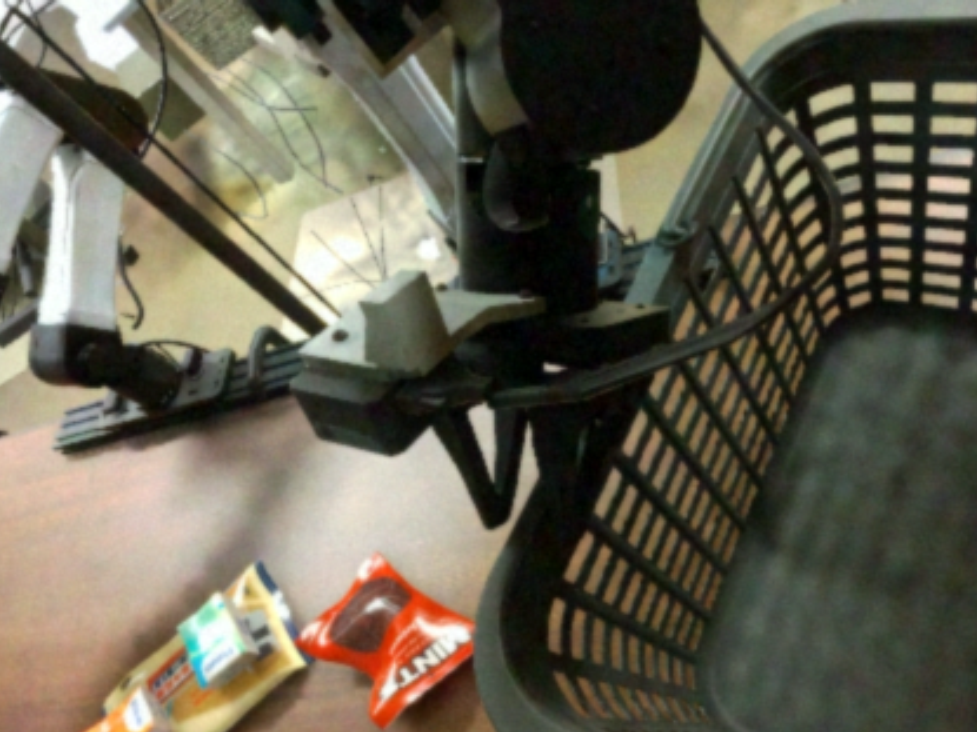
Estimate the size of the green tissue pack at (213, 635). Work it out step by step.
True size ~ 7.3 cm
Endpoints: (200, 609), (234, 677)
Size in the image = sqrt((234 - 200)**2 + (677 - 609)**2) = 76 px
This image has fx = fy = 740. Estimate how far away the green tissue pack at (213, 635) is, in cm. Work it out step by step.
Depth = focal length * true size / size in the image = 740 * 7.3 / 76 = 71.1 cm
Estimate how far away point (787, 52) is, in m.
0.426
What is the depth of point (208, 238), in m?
0.684
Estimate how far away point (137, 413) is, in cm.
90.6
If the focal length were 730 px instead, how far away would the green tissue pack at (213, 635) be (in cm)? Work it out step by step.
Depth = focal length * true size / size in the image = 730 * 7.3 / 76 = 70.1 cm
